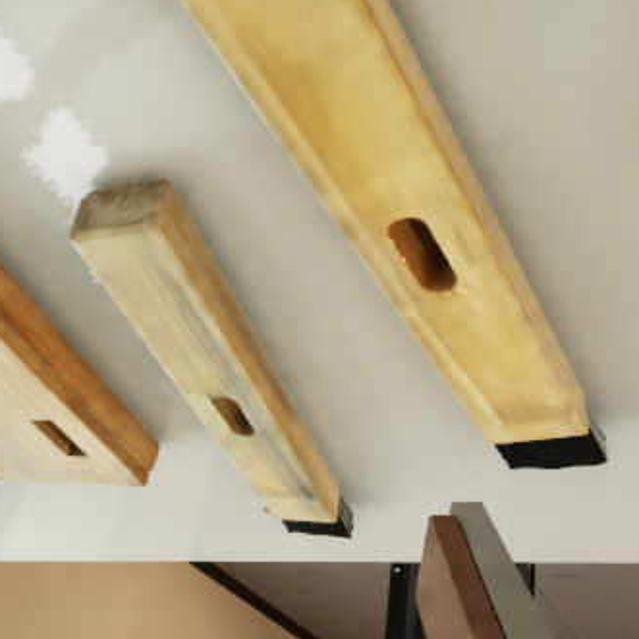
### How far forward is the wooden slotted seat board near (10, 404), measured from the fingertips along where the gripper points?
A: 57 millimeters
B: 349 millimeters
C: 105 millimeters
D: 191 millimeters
D

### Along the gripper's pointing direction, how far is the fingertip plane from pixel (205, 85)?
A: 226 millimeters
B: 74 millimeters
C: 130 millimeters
C

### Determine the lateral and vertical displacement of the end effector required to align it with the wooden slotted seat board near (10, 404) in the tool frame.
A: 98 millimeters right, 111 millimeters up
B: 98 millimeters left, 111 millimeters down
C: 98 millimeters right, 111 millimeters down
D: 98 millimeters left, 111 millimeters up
B

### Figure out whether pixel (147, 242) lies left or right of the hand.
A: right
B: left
B

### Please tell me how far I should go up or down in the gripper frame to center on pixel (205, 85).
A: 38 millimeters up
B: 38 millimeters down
A

